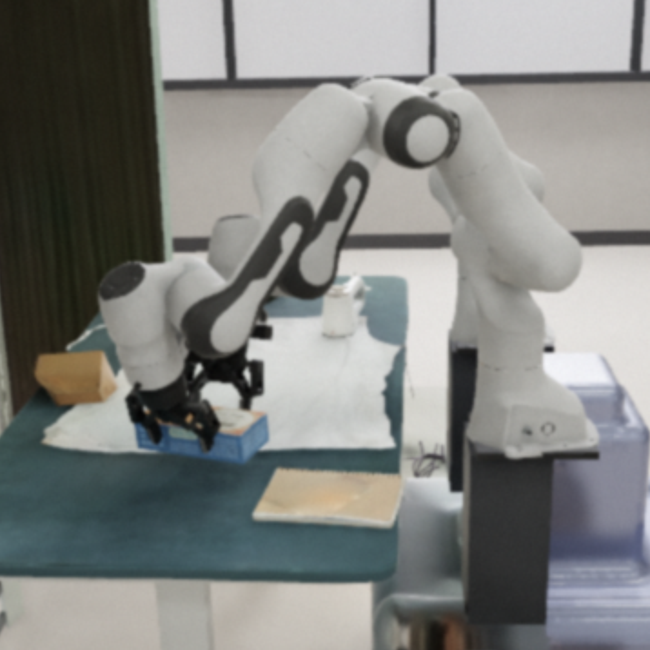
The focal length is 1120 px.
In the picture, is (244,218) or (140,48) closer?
(244,218)

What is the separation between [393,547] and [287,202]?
51.5cm

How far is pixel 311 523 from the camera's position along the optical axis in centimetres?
168.4

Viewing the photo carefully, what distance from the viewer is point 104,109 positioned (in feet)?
9.988

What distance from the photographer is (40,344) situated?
315.2 centimetres

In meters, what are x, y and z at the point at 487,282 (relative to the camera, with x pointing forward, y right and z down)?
(1.846, 0.268, -0.070)

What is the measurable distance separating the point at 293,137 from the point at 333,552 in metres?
0.591

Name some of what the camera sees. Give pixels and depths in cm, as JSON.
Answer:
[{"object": "brown spiral notebook", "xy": [325, 500], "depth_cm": 173.2}, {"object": "brown cardboard box", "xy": [91, 376], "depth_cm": 215.4}, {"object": "white handheld appliance", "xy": [334, 304], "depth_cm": 242.4}]

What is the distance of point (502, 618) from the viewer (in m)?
1.990

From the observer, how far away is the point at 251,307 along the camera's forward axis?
5.096ft

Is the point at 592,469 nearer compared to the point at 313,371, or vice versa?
the point at 592,469

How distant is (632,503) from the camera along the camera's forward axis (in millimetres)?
2120

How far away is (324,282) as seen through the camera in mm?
1804

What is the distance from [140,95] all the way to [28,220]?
45.7 centimetres

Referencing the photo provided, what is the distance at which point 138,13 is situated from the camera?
301.1 centimetres

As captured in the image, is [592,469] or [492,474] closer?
[492,474]

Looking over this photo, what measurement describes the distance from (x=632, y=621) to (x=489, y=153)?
921 mm

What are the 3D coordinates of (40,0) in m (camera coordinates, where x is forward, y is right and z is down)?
(2.897, -0.729, -0.832)
